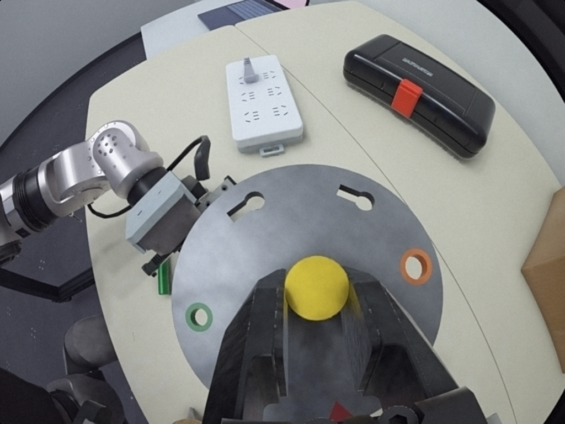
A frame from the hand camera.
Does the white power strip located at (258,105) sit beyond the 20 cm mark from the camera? Yes
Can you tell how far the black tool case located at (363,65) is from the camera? 28.8 cm
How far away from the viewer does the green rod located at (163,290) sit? 23.0 cm
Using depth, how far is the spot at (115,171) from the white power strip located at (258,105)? 19.8 cm
